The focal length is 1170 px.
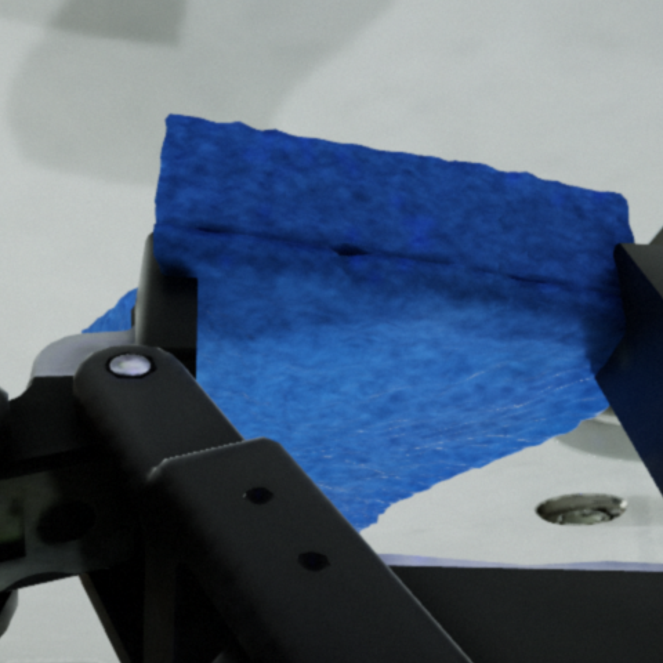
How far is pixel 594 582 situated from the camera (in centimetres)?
10.2

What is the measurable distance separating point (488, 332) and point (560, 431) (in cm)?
3.7

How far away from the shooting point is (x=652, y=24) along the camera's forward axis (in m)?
0.289

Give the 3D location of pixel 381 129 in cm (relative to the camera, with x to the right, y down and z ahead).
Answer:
(1.4, -5.6, 32.4)

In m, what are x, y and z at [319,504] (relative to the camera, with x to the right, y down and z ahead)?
(-0.001, 0.014, 0.096)

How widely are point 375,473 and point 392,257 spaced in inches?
2.59

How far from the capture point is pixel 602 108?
0.320 metres

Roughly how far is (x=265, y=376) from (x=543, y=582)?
0.077 m

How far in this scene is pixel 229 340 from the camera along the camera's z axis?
0.162 metres

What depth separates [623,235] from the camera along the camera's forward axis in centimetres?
17.1

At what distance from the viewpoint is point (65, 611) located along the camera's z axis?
2.834 ft

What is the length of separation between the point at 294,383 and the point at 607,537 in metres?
0.553

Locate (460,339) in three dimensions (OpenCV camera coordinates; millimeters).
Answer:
(17, 1, 163)

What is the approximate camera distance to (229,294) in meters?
0.150

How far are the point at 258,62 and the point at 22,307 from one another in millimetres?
165

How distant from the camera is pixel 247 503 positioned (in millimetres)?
95

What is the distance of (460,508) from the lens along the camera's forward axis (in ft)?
2.111
